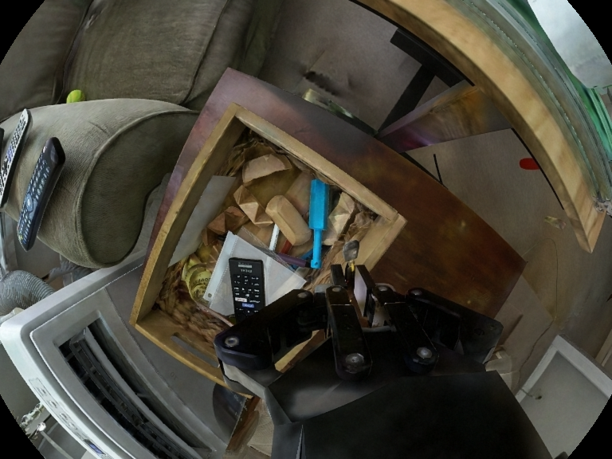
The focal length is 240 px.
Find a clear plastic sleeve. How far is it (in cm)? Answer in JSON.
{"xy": [276, 284], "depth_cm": 29.9}
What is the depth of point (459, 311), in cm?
9.6
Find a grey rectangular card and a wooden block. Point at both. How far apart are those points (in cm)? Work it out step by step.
Grey rectangular card: pixel (204, 209), depth ~ 26.8 cm
Wooden block: pixel (298, 226), depth ~ 29.7 cm
Gap across the image ~ 11.4 cm
Depth gap = 29.7 - 26.8 = 2.9 cm
Distance = sqrt(gap across the image**2 + depth gap**2) = sqrt(11.4**2 + 2.9**2) = 11.8 cm
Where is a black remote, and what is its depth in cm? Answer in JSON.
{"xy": [49, 158], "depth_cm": 15.8}
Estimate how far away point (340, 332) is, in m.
0.08
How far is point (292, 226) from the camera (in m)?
0.29
